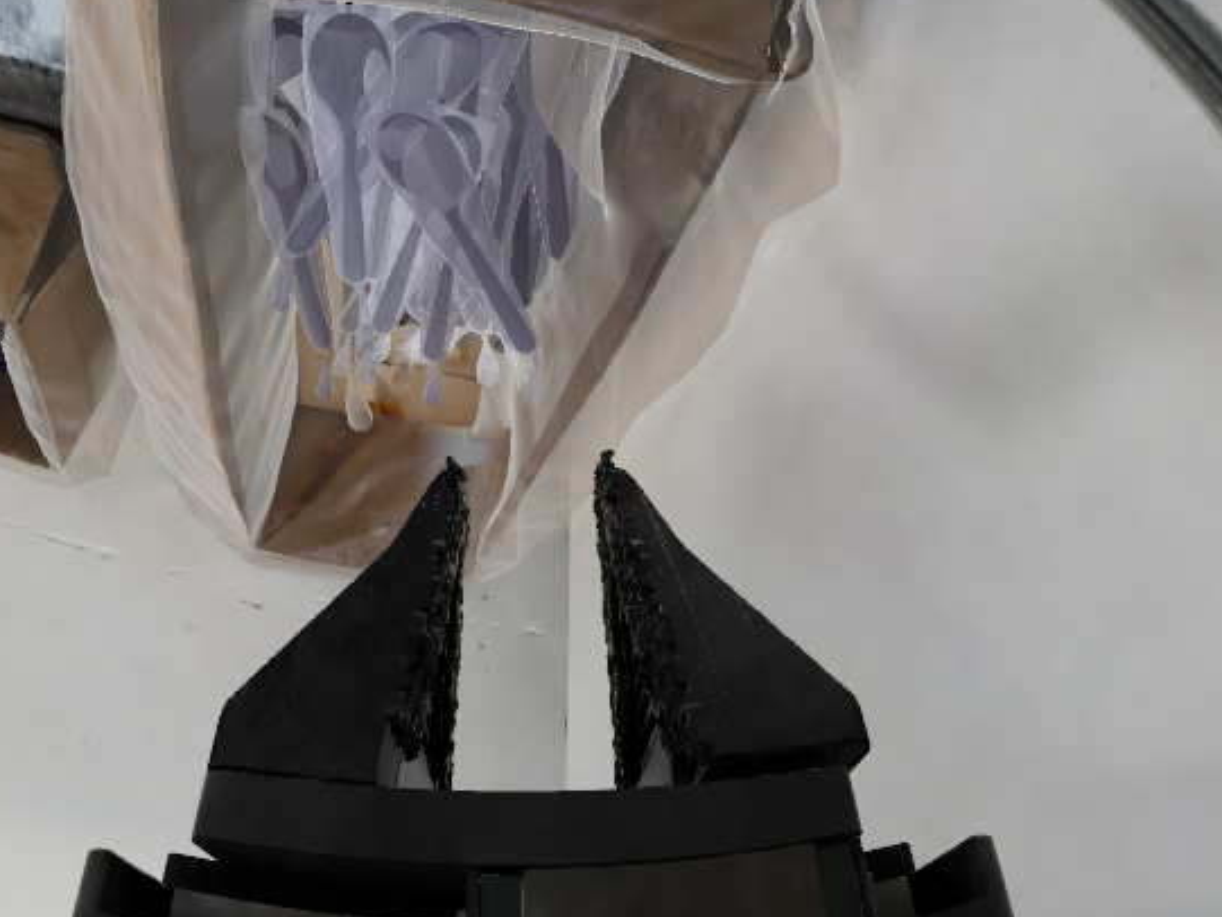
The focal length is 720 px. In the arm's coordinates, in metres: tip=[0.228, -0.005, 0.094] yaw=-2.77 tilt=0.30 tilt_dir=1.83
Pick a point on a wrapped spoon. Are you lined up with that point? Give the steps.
Wrapped spoon: pixel (450, 215)
Where the gripper would land: (542, 56)
Gap right in the picture ~ -0.037 m
Gap up in the picture ~ -0.079 m
Picture right, in the arm's axes = (cos(yaw), sin(yaw)) = (cos(-2.77), sin(-2.77)) = (-0.932, -0.363)
Picture up, in the arm's axes = (-sin(yaw), cos(yaw)) = (0.363, -0.932)
Move = gap right * picture right + gap up * picture up = -0.037 * (-0.932, -0.363) + (-0.079) * (0.363, -0.932) = (0.006, 0.087) m
Goal = tip + move = (0.228, -0.005) + (0.006, 0.087) = (0.234, 0.082) m
Length of the move = sqrt(0.006**2 + 0.087**2) = 0.087 m
Lined up (within 0.02 m)? 0.087 >= 0.02, so no
